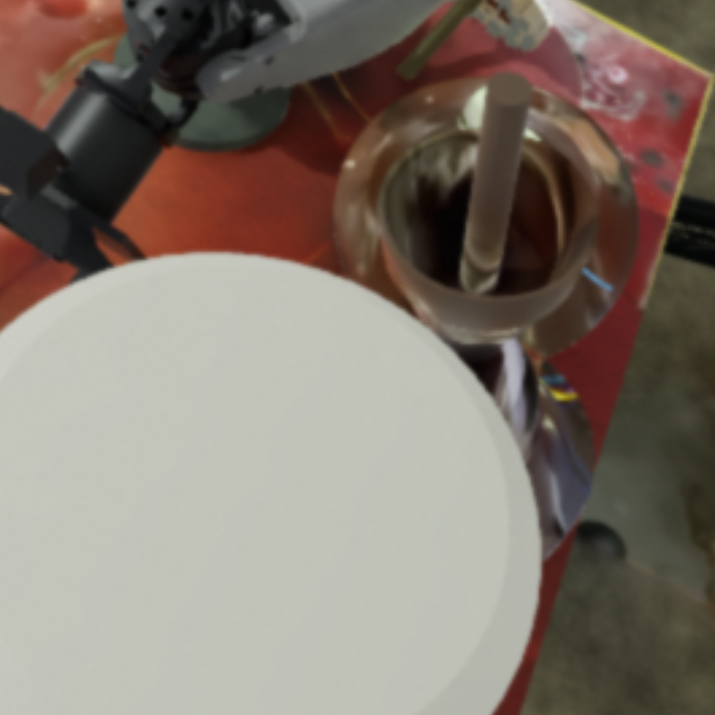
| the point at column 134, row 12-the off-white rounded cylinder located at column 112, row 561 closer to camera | the off-white rounded cylinder located at column 112, row 561 |
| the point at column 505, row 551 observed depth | 50 centimetres |
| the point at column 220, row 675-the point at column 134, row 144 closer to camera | the point at column 220, row 675 |
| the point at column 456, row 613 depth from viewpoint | 49 centimetres |
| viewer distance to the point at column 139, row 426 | 49 centimetres |
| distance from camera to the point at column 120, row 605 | 46 centimetres |
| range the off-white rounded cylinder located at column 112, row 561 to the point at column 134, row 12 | 34 centimetres |
